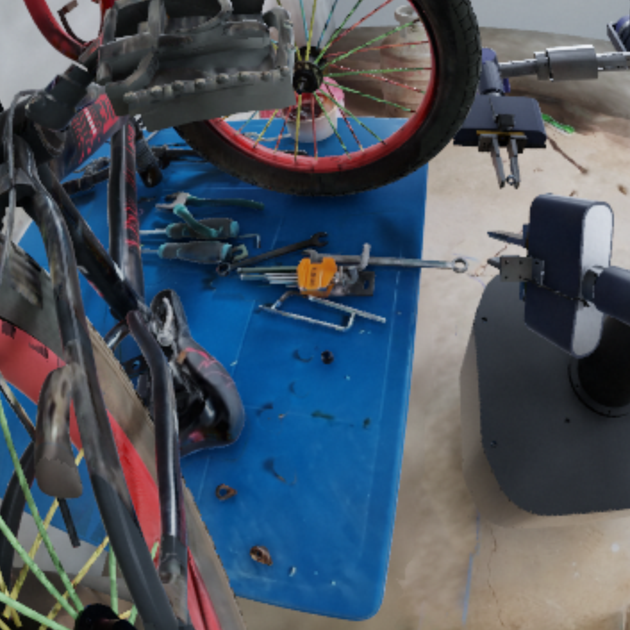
Along the camera's viewing axis, the green handled pliers @ x=175, y=207 is 0.68 metres out.
Looking through the camera, the bicycle wheel @ x=461, y=75 is about 0.45 metres away.
Point x=614, y=284 lies at roughly 0.32 metres from the camera.
The distance from the green handled pliers @ x=175, y=207 to point x=589, y=364 is 0.80 metres.
Between point x=495, y=61 and point x=47, y=475, the nearer to the camera turns out to be point x=47, y=475.
